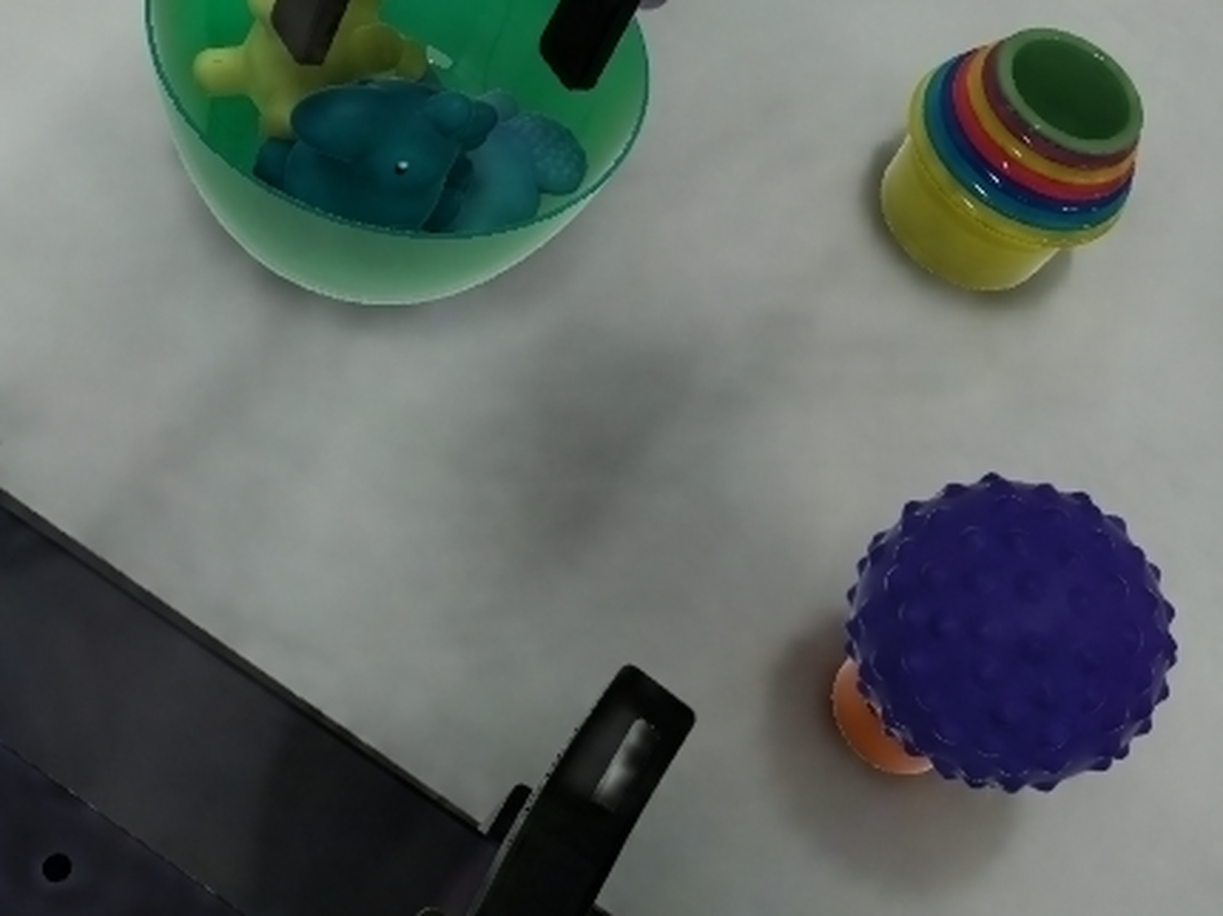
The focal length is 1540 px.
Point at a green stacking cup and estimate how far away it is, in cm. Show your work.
Pixel: (1056, 98)
Edge pixels: (1001, 47), (1137, 138)
Span in pixels = √((1137 − 1001)² + (138 − 47)²) = 164 px
Actual span ≈ 5.5 cm
Distance from the camera = focal length × actual span ÷ span in pixels = 1540 × 5.5 ÷ 164 = 51.6 cm
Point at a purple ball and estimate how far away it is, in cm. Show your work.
Pixel: (1005, 644)
Edge pixels: (858, 691), (1160, 577)
Span in pixels = √((1160 − 858)² + (691 − 577)²) = 323 px
Actual span ≈ 8.2 cm
Distance from the camera = focal length × actual span ÷ span in pixels = 1540 × 8.2 ÷ 323 = 39.1 cm
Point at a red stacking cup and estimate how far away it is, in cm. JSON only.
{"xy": [1016, 172], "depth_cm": 51.8}
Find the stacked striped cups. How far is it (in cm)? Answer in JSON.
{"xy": [917, 189], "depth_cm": 55.5}
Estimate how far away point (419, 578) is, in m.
0.46
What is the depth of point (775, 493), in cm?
50.9
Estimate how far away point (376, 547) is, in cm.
46.6
